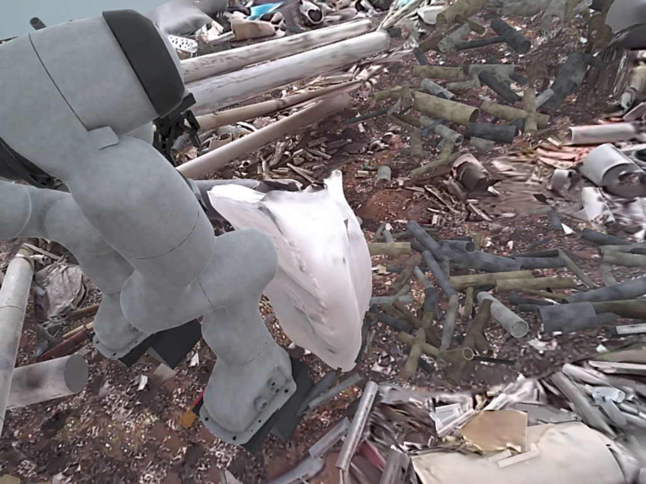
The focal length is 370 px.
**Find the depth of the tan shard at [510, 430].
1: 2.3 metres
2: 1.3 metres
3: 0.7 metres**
3: 0.7 metres

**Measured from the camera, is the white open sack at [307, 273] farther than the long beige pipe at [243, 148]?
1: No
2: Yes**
1: No

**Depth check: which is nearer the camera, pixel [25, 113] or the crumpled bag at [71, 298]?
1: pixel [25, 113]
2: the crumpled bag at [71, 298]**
1: pixel [25, 113]

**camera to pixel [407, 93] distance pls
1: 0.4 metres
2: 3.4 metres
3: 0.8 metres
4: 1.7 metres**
4: 1.7 metres

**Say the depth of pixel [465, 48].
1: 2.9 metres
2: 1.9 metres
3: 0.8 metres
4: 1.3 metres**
2: 1.9 metres

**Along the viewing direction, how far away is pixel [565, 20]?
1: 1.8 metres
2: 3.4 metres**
1: 1.8 metres

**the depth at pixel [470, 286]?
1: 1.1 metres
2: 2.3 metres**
1: 1.1 metres

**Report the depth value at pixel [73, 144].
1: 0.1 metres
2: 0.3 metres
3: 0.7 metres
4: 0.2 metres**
2: 0.3 metres

